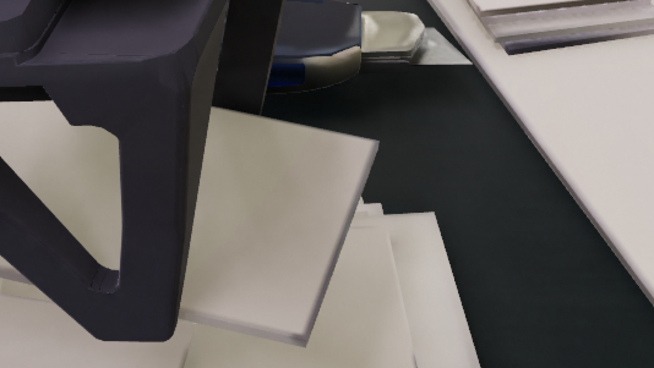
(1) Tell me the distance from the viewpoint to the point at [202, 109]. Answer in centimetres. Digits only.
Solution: 22.5
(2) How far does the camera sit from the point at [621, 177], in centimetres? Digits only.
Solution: 39.0
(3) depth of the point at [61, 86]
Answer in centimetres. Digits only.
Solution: 20.9
